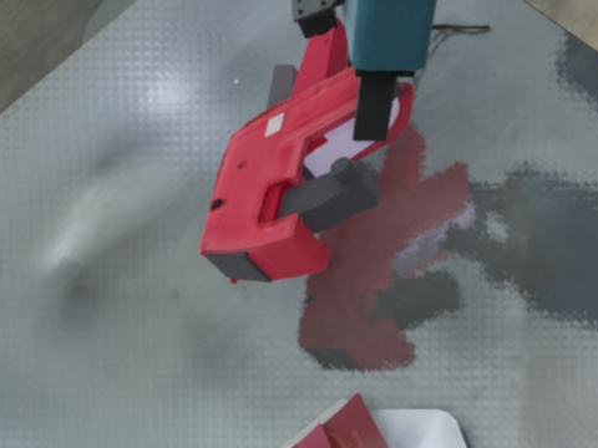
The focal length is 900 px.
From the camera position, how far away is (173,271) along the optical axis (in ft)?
2.55

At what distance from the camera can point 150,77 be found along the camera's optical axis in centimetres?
105.7

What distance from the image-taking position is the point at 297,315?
652 millimetres

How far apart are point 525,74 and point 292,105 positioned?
0.18m

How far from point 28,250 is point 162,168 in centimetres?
18.4

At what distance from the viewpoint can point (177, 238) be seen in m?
0.81

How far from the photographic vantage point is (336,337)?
61.5 centimetres

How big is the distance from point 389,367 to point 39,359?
38.1cm

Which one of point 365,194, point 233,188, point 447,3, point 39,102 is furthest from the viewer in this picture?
point 39,102

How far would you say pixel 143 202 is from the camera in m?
0.88

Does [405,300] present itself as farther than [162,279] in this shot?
No

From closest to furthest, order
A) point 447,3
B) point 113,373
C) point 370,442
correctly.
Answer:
point 370,442 → point 113,373 → point 447,3

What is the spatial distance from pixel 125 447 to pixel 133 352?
0.300ft

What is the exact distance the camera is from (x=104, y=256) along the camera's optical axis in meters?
0.86

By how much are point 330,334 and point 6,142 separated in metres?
0.73

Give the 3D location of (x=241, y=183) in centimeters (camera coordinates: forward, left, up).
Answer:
(64.5, 4.2, 2.9)

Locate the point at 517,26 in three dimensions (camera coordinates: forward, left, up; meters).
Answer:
(0.718, -0.174, 0.157)

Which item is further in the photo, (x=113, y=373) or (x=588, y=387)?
(x=113, y=373)

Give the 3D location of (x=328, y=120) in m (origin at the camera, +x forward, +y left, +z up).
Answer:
(0.631, -0.021, 0.073)

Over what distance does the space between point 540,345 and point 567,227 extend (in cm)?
8.5

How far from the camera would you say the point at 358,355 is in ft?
1.95

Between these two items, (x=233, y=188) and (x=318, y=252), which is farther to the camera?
(x=233, y=188)

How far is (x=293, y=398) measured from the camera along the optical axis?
60.3 cm
